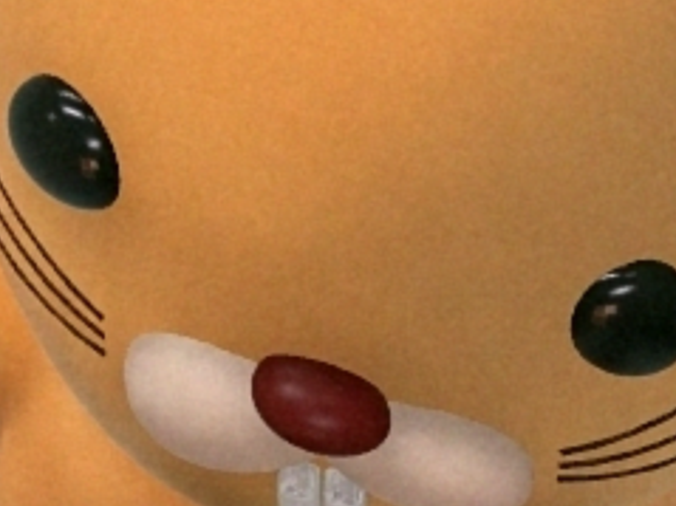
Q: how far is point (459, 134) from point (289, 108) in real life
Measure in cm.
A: That's roughly 1.3 centimeters.
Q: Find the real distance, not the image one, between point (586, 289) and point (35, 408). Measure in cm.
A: ~10.8 centimeters
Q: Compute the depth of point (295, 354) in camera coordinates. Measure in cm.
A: Depth: 14.9 centimeters.
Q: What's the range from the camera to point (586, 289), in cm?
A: Estimated at 14.3 centimeters.
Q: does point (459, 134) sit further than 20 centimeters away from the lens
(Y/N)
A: N
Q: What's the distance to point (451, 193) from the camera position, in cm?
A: 13.5 centimeters.
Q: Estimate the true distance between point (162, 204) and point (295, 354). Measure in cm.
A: Just about 1.7 centimeters.
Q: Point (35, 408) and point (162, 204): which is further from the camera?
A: It's point (35, 408).
